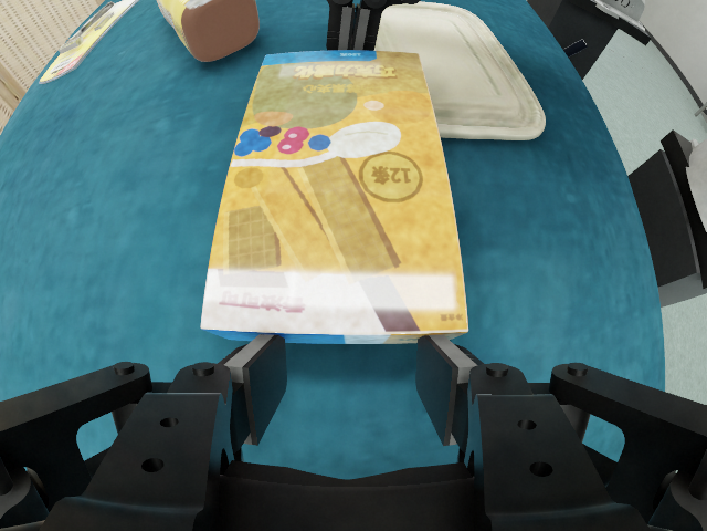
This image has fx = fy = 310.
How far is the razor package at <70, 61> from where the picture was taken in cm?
21.9

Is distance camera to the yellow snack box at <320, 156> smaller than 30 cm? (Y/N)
Y

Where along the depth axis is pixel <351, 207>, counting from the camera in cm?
10.8

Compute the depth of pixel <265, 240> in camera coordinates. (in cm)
10.4

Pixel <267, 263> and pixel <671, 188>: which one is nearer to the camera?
pixel <267, 263>

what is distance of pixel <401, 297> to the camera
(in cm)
9.7

